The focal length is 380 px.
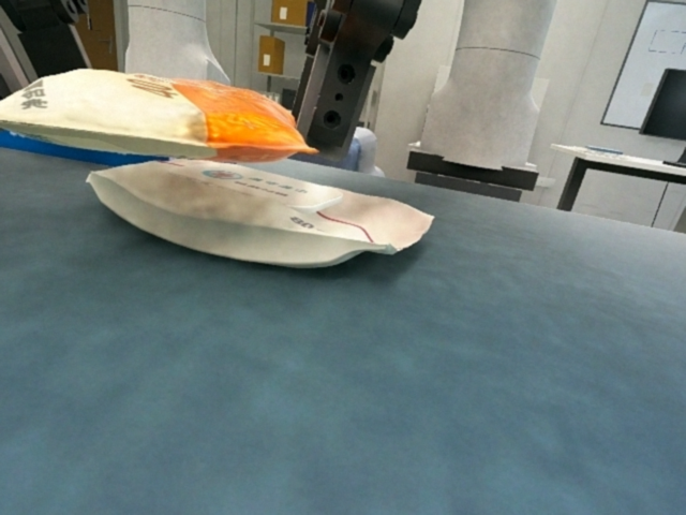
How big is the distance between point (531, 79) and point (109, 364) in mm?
559

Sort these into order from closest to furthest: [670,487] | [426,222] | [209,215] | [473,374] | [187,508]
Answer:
[187,508]
[670,487]
[473,374]
[209,215]
[426,222]

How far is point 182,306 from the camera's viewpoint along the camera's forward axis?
13.7 centimetres

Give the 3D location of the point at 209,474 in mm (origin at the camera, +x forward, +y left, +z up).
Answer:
(80, 28, -45)

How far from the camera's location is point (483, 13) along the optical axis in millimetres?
468

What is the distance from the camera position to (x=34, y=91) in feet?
0.38

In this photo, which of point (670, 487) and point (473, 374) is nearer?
point (670, 487)

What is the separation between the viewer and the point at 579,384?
0.416 feet

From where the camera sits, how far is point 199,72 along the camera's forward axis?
1.973 feet

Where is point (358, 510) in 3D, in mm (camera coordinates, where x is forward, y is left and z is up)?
(77, -3, -51)

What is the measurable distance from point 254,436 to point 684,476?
10.8 cm

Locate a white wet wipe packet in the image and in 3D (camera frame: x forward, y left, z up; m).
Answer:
[227,218], at (0.164, 0.049, 0.017)

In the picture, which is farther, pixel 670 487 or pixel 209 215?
pixel 209 215

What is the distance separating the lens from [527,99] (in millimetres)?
503

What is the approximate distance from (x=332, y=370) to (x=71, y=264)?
0.12m

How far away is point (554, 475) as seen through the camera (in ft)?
0.30

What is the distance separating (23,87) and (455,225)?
25.1 centimetres

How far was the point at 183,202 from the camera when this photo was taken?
0.18m
